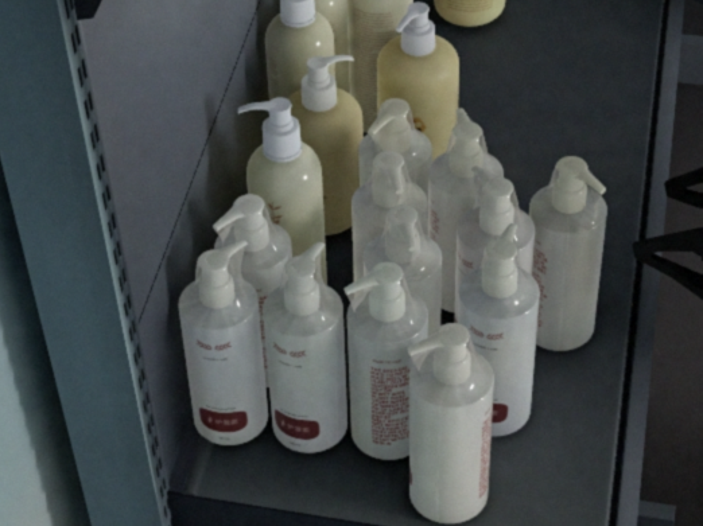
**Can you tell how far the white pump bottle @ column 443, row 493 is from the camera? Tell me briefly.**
Approximately 1.21 m.

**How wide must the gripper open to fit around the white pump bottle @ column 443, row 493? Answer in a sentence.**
It measures about 0.06 m.

